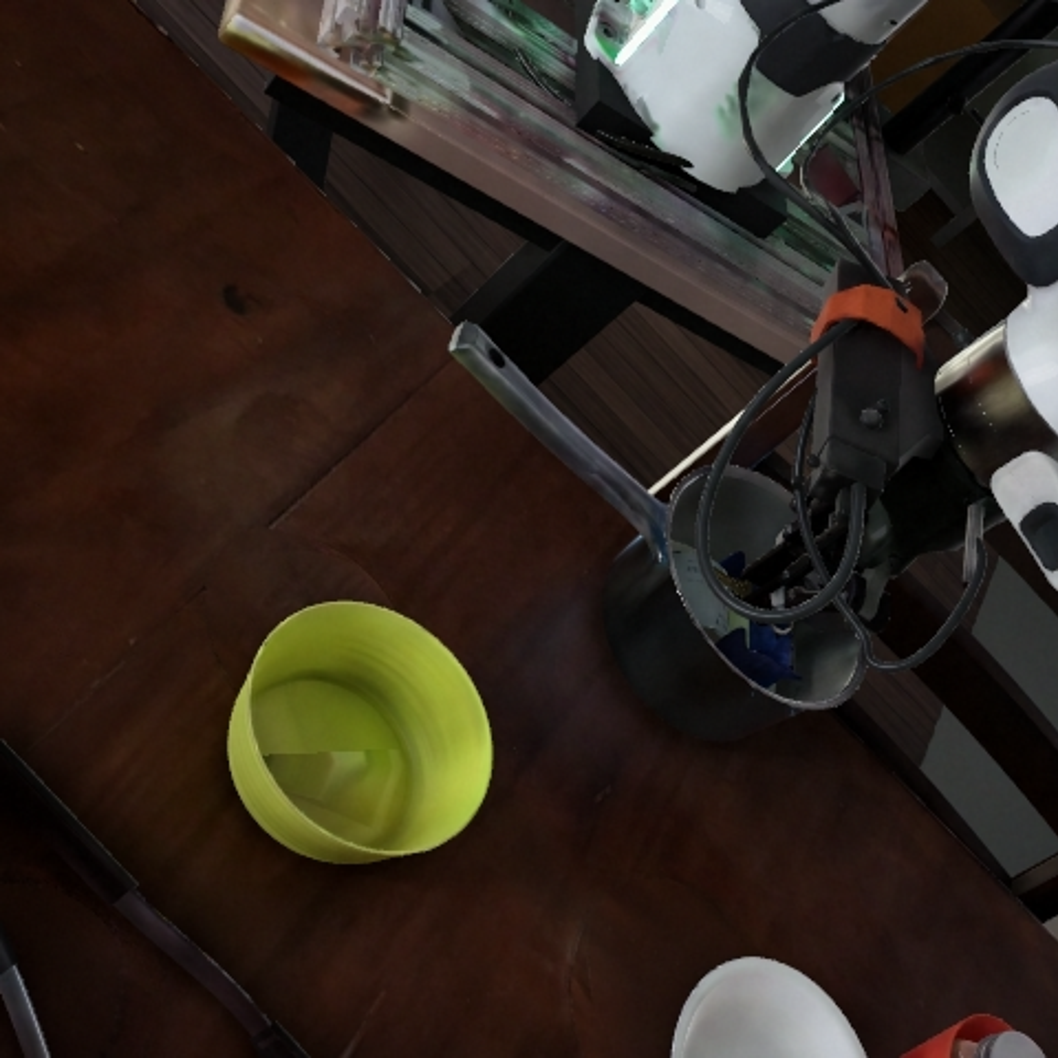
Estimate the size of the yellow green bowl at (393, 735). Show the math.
Actual size ~ 12.0 cm
Edge pixels: (229, 732), (491, 732)
Apparent size = 491 - 229 = 262 px
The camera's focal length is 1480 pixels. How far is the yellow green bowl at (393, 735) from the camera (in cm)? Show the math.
Distance = focal length * actual size / apparent size = 1480 * 12.0 / 262 = 67.8 cm
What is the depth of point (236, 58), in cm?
201.7
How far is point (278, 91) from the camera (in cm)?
93.1
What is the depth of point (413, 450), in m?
0.810
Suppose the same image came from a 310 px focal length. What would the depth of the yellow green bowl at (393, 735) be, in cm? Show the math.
Distance = focal length * actual size / apparent size = 310 * 12.0 / 262 = 14.2 cm
